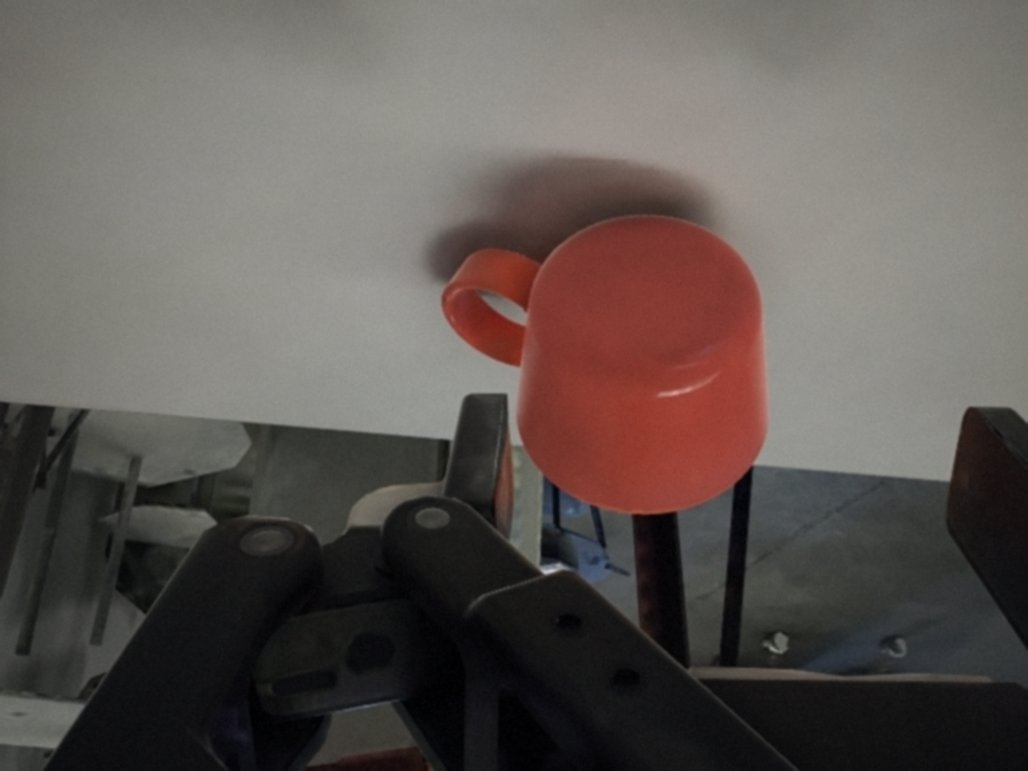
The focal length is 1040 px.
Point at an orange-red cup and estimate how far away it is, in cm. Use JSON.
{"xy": [596, 390], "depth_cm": 20.1}
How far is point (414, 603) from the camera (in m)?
0.118
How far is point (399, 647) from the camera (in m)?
0.119
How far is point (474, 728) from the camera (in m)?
0.105
